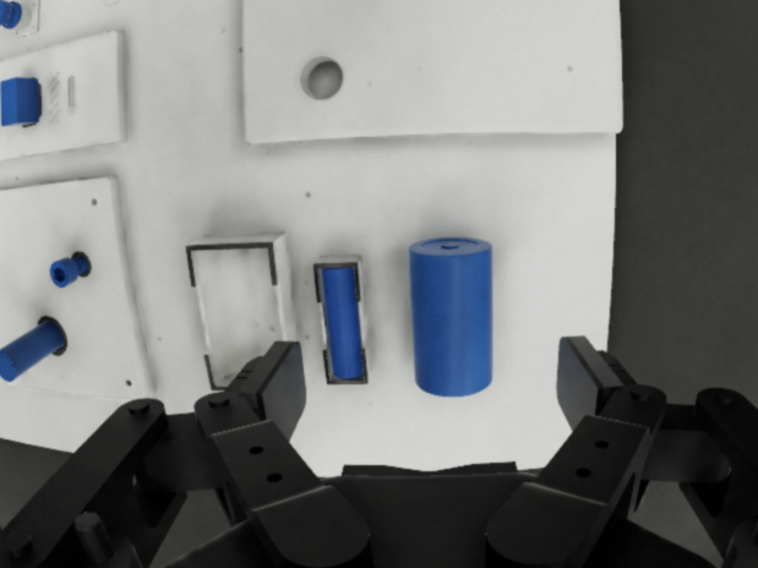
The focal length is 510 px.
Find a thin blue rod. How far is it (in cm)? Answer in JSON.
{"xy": [341, 331], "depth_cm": 20.7}
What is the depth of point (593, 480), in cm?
7.0
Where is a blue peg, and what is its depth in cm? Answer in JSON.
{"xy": [7, 366], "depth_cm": 16.6}
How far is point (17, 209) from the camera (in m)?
0.190
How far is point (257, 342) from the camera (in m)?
0.220
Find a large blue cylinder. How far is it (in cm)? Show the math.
Pixel: (448, 312)
Endpoints: (449, 237), (454, 396)
Size in the image = sqrt((454 - 449)^2 + (396 - 237)^2) = 159 px
Physical size ≈ 6.3 cm
Depth = focal length * physical size / size in the image = 510 * 6.3 / 159 = 20.2 cm
